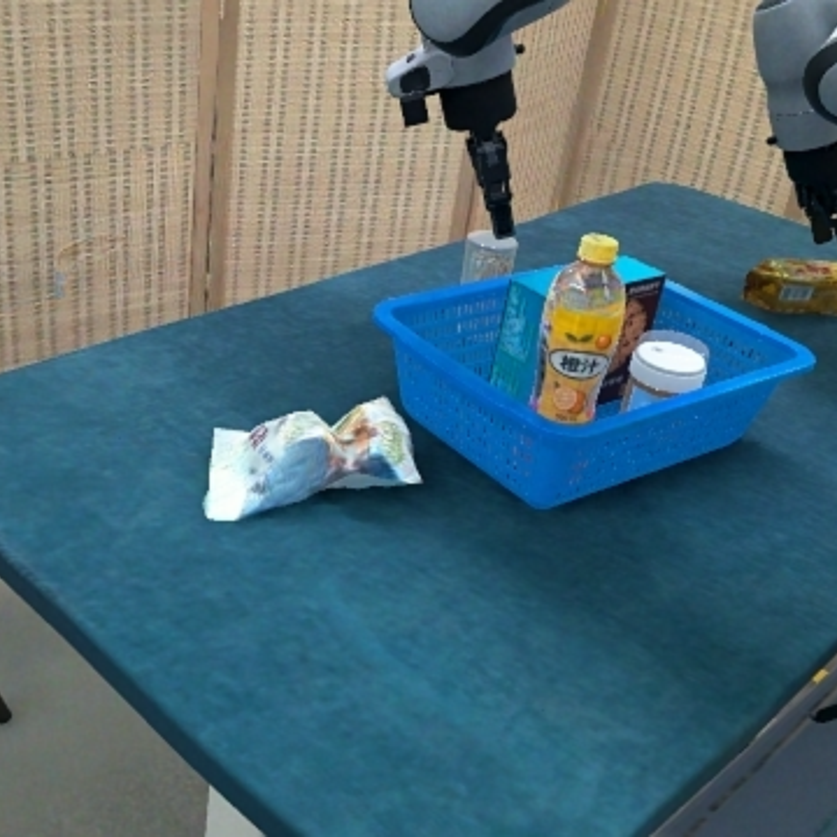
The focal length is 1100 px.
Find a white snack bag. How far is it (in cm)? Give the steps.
Position in the image: (380, 459)
Edge pixels: (209, 477), (411, 437)
Size in pixels = √((411 − 209)² + (477 − 437)²) = 206 px
True size ≈ 17.3 cm
Distance from the camera = focal length × true size ÷ size in pixels = 1100 × 17.3 ÷ 206 = 92.4 cm
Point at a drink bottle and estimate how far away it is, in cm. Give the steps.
Position in the image: (589, 315)
Edge pixels: (539, 331), (616, 348)
Size in pixels = √((616 − 539)² + (348 − 331)²) = 79 px
True size ≈ 6.5 cm
Distance from the camera = focal length × true size ÷ size in pixels = 1100 × 6.5 ÷ 79 = 90.5 cm
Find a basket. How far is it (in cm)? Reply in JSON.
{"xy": [547, 475], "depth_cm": 91.6}
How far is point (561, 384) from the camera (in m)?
0.941
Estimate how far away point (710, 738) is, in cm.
73.4
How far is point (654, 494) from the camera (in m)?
0.993
